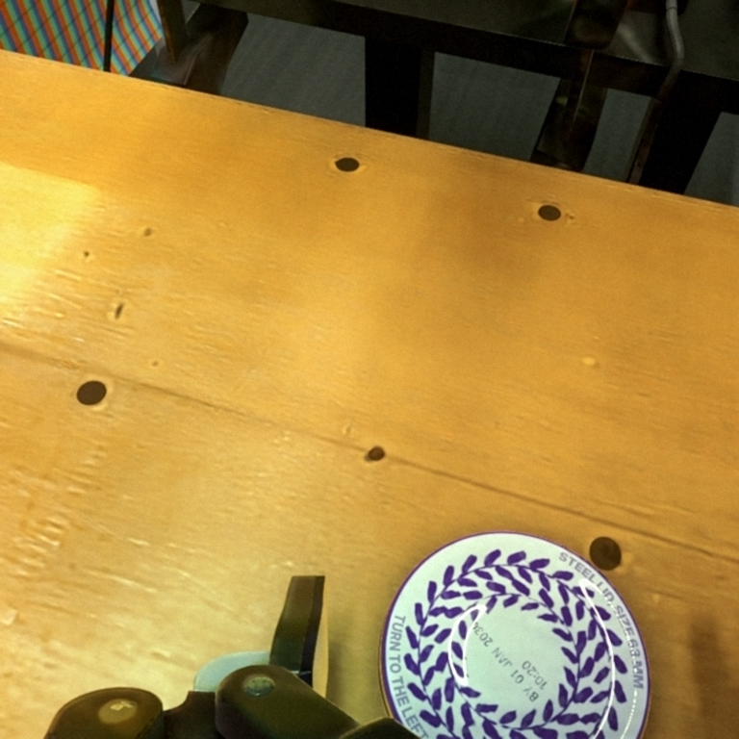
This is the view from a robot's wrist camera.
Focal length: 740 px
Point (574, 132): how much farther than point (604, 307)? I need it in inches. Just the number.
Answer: 5.4
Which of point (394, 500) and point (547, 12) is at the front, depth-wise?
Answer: point (394, 500)
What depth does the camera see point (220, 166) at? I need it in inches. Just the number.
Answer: 11.5
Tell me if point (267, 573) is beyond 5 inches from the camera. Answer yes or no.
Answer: Yes
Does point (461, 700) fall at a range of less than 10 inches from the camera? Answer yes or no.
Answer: Yes
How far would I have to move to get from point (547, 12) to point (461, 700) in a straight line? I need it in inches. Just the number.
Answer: 13.4
